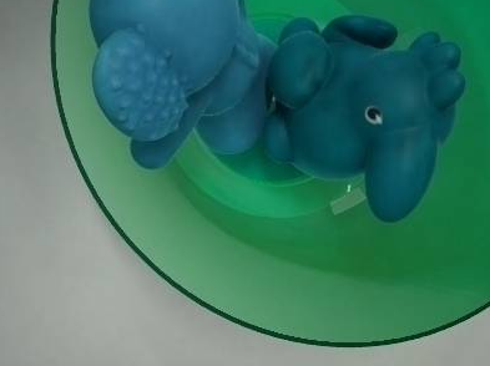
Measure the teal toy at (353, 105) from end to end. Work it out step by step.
Real size ≈ 5.9 cm
Opposite edges: (266, 72), (446, 140)
Size in pixels = √((446 − 266)² + (140 − 72)²) = 192 px
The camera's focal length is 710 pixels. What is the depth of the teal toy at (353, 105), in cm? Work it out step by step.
Distance from the camera = focal length × real size ÷ size in pixels = 710 × 5.9 ÷ 192 = 21.8 cm
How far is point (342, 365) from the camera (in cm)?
25.4
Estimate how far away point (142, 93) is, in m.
0.17
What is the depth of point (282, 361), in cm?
25.0
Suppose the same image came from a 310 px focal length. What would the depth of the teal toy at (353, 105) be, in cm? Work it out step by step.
Distance from the camera = focal length × real size ÷ size in pixels = 310 × 5.9 ÷ 192 = 9.5 cm
